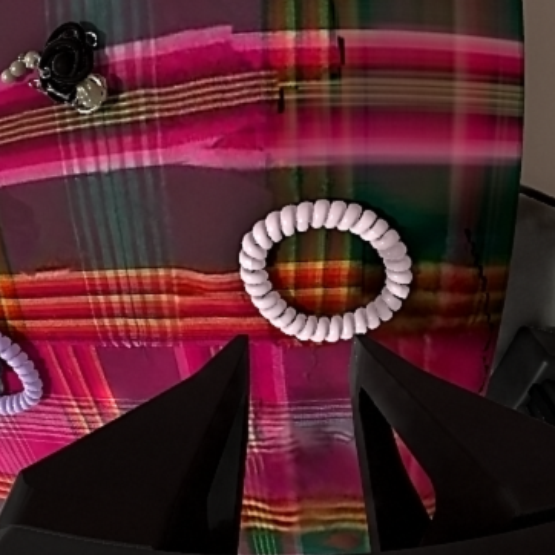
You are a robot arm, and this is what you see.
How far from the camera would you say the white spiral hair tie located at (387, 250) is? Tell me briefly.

Looks like 14.5 centimeters.

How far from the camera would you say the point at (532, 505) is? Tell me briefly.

Looks like 3.5 centimeters.

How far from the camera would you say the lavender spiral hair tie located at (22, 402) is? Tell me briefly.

Looks like 18.0 centimeters.

